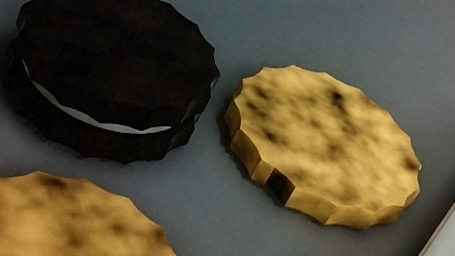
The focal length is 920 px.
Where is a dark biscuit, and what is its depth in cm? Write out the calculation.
Pixel: (79, 62)
Opposite edges: (17, 29), (200, 113)
Span in pixels = √((200 − 17)² + (113 − 29)²) = 201 px
Actual span ≈ 4.2 cm
Distance from the camera = focal length × actual span / span in pixels = 920 × 4.2 / 201 = 19.2 cm
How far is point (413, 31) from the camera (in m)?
0.304
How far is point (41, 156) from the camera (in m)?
0.188
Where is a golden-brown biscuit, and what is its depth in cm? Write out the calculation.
Pixel: (282, 131)
Opposite edges: (231, 102), (416, 195)
Span in pixels = √((416 − 231)² + (195 − 102)²) = 207 px
Actual span ≈ 5.0 cm
Distance from the camera = focal length × actual span / span in pixels = 920 × 5.0 / 207 = 22.2 cm
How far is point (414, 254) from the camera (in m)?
0.215
